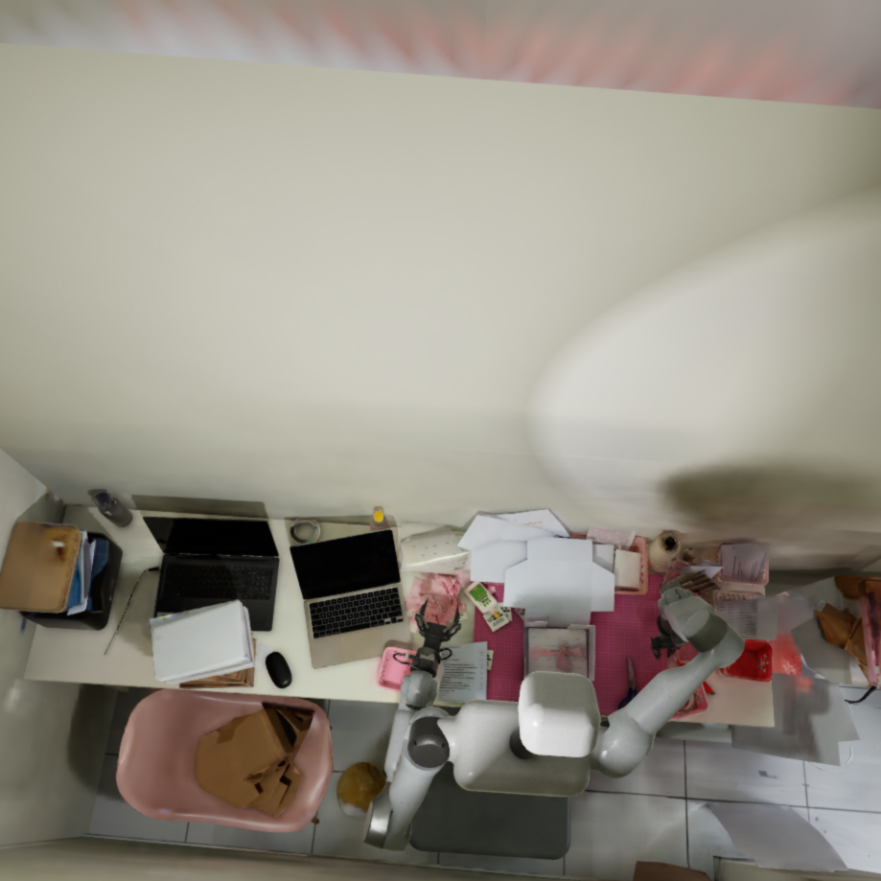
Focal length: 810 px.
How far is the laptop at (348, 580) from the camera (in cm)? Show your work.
Real span ≈ 38.6 cm
Endpoints: (340, 536), (362, 659)
Span in pixels = √((362 - 340)² + (659 - 536)²) = 125 px
Depth = focal length · real span / span in pixels = 810 · 38.6 / 125 = 250.1 cm
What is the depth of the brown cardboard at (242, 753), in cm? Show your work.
Real span ≈ 33.4 cm
Endpoints: (196, 745), (295, 763)
Span in pixels = √((295 - 196)² + (763 - 745)²) = 101 px
Depth = focal length · real span / span in pixels = 810 · 33.4 / 101 = 267.9 cm
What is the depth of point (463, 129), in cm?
109.1
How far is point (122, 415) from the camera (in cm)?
198.0
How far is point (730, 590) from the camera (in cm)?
253.6
